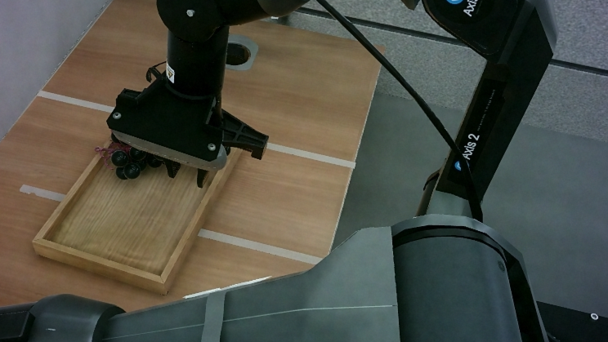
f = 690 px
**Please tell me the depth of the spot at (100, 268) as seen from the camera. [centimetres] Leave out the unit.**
75.3

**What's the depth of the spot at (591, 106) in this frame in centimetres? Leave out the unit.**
107.9

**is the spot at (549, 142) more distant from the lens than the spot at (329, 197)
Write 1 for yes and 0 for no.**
1

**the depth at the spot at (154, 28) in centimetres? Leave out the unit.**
107.3

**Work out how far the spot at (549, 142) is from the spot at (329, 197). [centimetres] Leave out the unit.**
48.3

